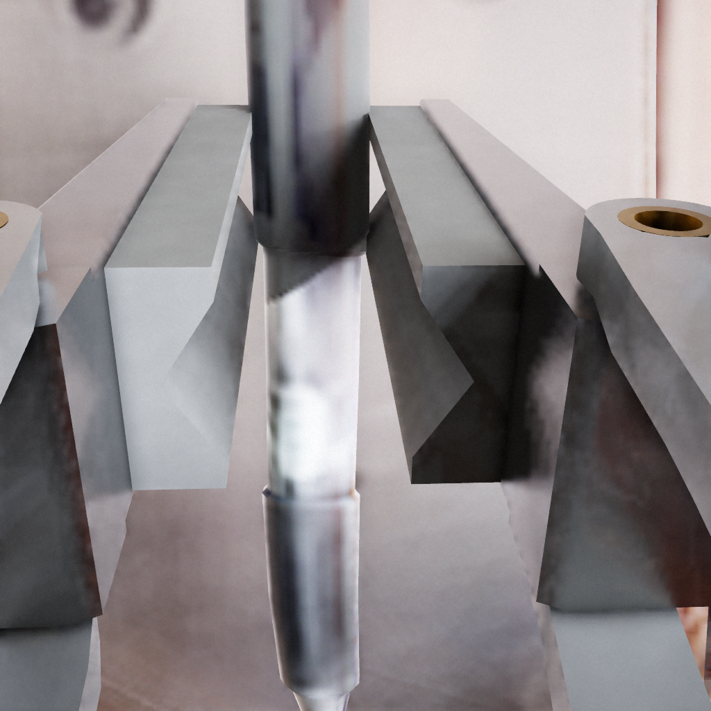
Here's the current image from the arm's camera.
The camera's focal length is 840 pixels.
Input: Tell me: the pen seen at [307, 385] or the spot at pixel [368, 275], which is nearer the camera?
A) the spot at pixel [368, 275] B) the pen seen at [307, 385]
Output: B
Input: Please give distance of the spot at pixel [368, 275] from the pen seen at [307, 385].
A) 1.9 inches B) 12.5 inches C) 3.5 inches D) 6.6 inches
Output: A
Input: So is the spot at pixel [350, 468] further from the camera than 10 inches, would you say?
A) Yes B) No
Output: B
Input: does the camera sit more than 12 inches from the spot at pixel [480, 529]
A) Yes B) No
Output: B
